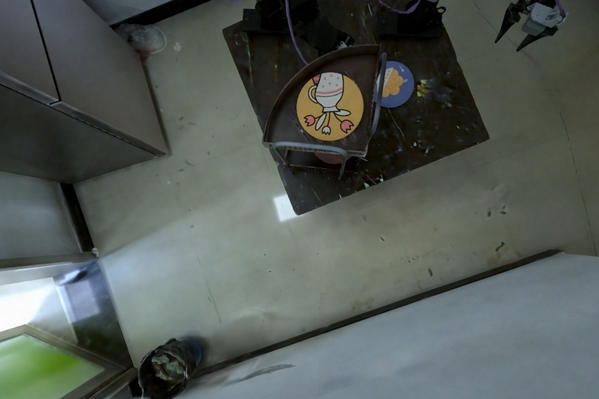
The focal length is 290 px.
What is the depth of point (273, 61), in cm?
100.6
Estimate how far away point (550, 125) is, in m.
1.65
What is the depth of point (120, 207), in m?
1.77
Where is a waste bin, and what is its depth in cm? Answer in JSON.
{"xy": [159, 373], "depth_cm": 159.4}
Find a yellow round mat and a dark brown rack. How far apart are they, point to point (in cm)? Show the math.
Yellow round mat: at (330, 110), depth ~ 68.4 cm
Dark brown rack: at (351, 60), depth ~ 68.1 cm
Difference across the image ~ 12.9 cm
Depth difference = 68.4 - 68.1 = 0.3 cm
Total distance = sqrt(difference across the image**2 + depth difference**2) = sqrt(12.9**2 + 0.3**2) = 12.9 cm
